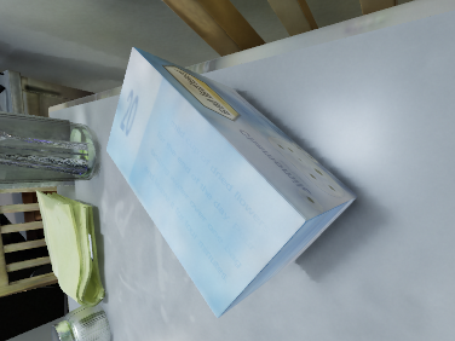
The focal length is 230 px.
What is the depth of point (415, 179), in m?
0.122
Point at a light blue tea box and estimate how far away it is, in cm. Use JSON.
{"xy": [217, 160], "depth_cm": 9.3}
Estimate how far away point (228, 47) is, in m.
0.222
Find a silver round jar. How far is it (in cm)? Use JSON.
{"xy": [91, 324], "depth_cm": 36.8}
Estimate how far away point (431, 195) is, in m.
0.119
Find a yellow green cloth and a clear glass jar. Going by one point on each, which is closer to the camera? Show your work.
Yellow green cloth: pixel (74, 236), depth ≈ 35.9 cm
Clear glass jar: pixel (35, 159), depth ≈ 27.5 cm
Depths: 27.5 < 35.9
Closer to the camera: clear glass jar
